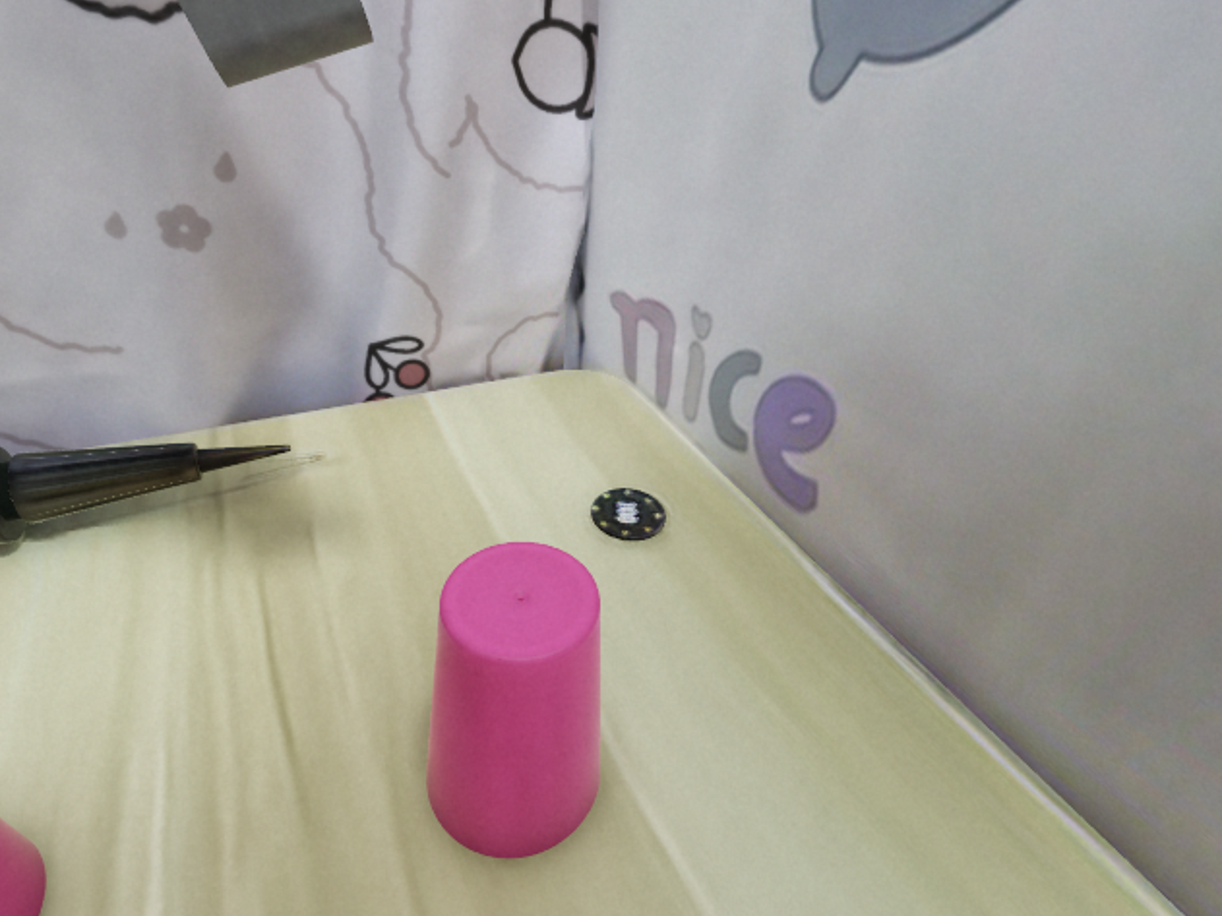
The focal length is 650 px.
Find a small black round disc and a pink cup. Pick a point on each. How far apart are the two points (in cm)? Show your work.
Small black round disc: at (609, 510), depth ≈ 33.5 cm
Pink cup: at (529, 614), depth ≈ 17.2 cm
Offset across the image ≈ 2.4 cm
Depth offset = 33.5 - 17.2 = 16.3 cm
Distance = √(offset across the image² + depth offset²) = √(2.4² + 16.3²) = 16.5 cm
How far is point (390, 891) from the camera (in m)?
0.190
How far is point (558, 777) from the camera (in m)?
0.187
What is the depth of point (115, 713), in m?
0.226
